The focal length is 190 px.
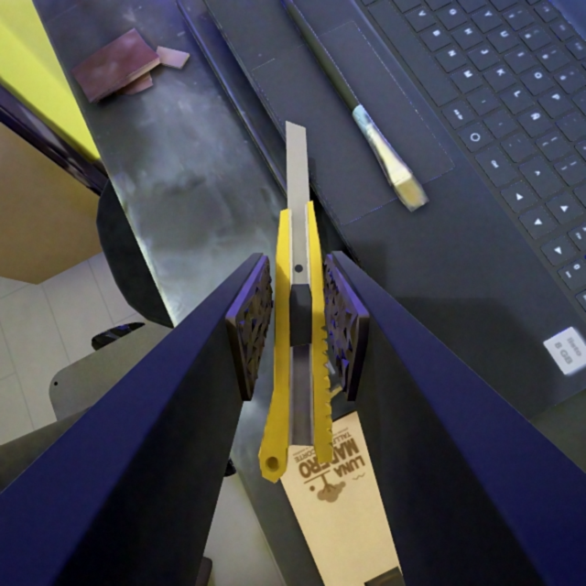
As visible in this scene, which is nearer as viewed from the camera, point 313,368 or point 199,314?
point 199,314

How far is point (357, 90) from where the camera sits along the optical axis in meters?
0.12

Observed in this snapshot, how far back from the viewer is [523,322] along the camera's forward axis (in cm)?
10.5

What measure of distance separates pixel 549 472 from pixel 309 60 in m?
0.20

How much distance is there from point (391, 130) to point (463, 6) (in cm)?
10.5

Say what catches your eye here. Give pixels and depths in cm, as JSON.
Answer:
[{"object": "paintbrush", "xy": [396, 179], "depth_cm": 11.3}, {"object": "yellow utility knife", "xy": [309, 357], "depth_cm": 8.0}, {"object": "reddish-brown rectangular slab", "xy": [104, 70], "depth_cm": 16.7}]

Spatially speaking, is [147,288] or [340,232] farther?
[147,288]

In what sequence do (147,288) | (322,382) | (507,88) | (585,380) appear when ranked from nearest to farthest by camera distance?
(322,382), (585,380), (507,88), (147,288)

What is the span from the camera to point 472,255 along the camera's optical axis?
0.361 feet

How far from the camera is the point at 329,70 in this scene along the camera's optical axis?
120 millimetres

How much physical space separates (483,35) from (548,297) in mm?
174

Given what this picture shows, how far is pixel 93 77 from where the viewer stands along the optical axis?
16.6 centimetres

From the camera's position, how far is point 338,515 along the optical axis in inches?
4.74

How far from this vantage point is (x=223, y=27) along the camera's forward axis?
0.438 feet

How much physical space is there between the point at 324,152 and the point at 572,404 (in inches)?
8.22

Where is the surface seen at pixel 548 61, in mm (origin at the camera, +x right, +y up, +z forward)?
(163, 147, 122)

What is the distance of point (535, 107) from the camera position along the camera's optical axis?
0.12 m

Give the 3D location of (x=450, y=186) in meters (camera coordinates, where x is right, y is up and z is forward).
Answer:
(0.095, 0.064, 0.115)
